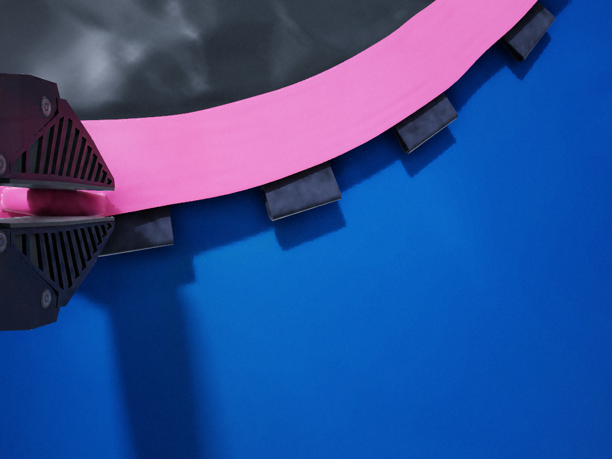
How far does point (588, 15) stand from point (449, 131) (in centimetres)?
12.0

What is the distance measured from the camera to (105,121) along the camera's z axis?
8.78 inches

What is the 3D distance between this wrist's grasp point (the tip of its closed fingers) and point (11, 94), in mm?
69

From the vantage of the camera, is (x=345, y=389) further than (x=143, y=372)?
Yes

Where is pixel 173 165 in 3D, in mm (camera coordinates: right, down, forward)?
(-55, -27, 233)

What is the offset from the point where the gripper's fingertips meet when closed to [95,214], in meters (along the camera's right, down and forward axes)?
(0.006, 0.004, 0.003)

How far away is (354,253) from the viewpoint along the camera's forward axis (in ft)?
0.94

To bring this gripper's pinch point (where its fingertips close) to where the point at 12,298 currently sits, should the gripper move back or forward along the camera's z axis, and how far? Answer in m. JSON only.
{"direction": "back", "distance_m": 0.061}

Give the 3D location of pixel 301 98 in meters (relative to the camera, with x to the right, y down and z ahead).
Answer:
(-0.002, -0.060, 0.256)

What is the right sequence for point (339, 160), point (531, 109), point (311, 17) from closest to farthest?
point (311, 17)
point (339, 160)
point (531, 109)

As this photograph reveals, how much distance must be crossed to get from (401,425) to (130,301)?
0.520 feet

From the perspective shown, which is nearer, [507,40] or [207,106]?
[207,106]

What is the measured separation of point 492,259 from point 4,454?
26.0cm

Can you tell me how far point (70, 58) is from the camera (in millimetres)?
222

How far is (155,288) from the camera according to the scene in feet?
0.83

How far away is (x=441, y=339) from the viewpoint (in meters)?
0.31

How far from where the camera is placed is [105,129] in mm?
222

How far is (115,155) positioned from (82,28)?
54 millimetres

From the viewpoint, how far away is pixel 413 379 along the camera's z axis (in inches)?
11.89

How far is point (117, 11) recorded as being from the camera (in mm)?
228

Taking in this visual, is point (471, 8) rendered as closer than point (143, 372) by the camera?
No

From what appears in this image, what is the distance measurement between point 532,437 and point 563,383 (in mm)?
37

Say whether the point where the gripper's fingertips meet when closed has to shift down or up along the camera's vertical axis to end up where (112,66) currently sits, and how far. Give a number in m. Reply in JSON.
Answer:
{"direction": "up", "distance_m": 0.057}

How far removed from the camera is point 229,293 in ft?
0.87

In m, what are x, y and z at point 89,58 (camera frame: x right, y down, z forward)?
(-0.087, -0.069, 0.224)

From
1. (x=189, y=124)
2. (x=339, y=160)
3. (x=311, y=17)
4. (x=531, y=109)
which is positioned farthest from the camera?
(x=531, y=109)

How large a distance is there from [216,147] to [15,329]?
121mm
